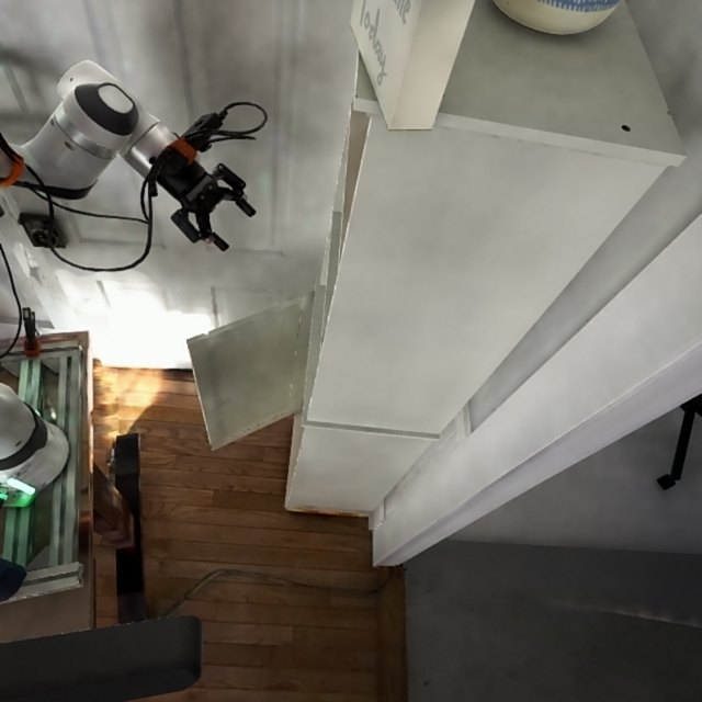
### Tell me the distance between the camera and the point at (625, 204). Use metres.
0.546 m

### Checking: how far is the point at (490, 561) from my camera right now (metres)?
1.851 m

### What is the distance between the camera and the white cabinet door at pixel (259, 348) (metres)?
1.354 m

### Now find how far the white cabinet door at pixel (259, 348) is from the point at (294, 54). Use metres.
0.678 m

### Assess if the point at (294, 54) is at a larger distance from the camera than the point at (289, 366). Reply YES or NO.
NO

